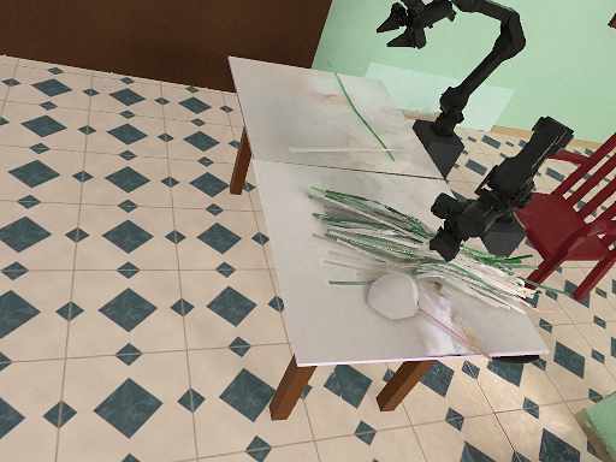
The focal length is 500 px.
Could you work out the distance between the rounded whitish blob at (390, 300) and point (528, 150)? That's roughly 1.4 ft.
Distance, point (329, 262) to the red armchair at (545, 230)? It comes to 4.0 ft.
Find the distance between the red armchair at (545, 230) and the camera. I'd say 6.4 ft.
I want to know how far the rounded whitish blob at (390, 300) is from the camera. It's 3.5 ft away.
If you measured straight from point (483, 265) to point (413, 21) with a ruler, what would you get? Approximately 2.3 ft.
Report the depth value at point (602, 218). Looks like 6.7 ft.
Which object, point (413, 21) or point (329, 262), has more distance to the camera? It's point (413, 21).
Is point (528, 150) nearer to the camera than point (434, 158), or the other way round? Looks like point (528, 150).
